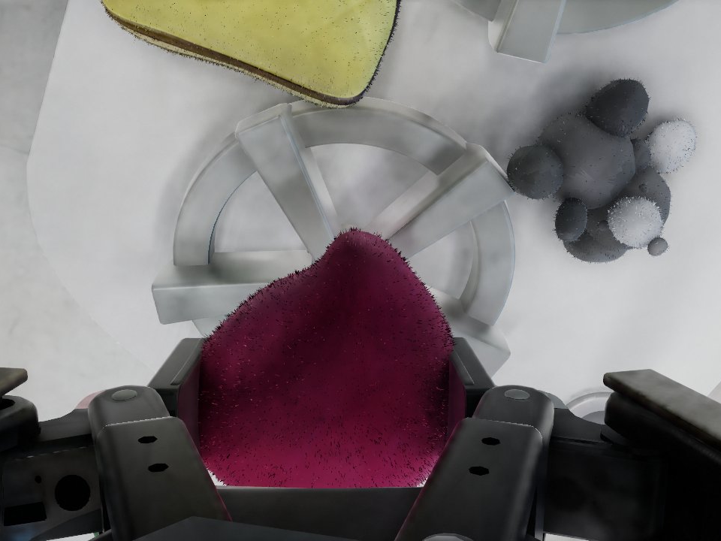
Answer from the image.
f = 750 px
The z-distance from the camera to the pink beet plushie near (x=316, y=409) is 139 millimetres.
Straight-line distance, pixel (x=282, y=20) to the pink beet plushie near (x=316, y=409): 113 millimetres.
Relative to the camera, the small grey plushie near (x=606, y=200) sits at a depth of 258 millimetres.
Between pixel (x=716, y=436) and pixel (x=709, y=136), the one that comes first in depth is pixel (x=716, y=436).
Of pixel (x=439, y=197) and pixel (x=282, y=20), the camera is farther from pixel (x=439, y=197).
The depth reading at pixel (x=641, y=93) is 248 millimetres.
